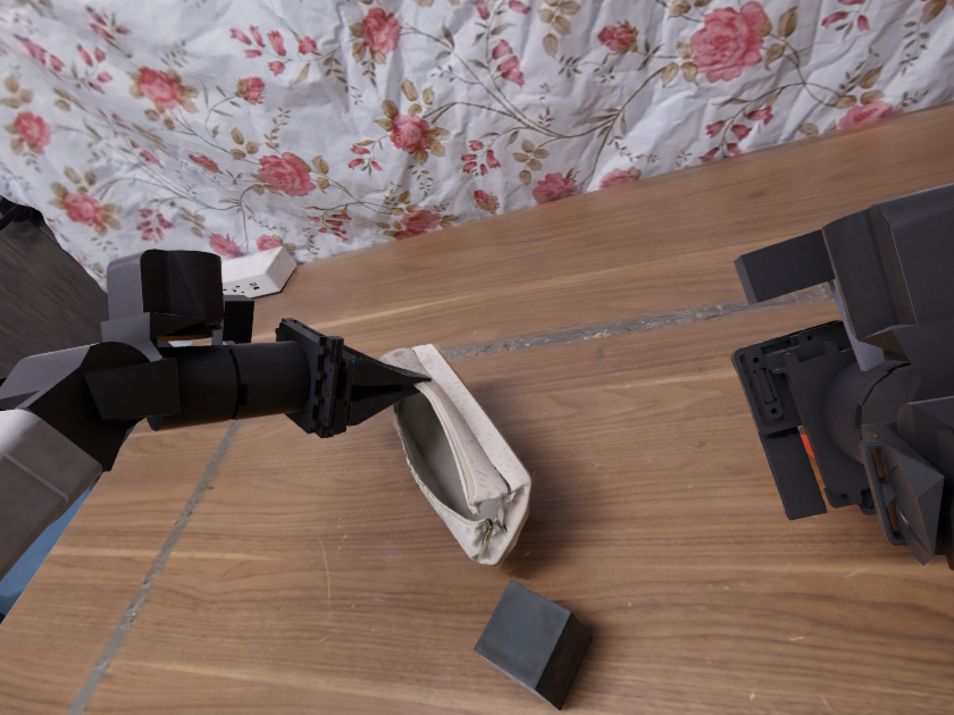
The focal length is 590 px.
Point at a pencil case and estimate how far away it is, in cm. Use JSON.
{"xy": [465, 448], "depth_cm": 44.6}
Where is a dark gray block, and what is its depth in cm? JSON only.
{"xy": [533, 652], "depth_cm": 39.2}
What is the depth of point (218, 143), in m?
0.81
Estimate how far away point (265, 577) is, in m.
0.59
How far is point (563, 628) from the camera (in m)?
0.39
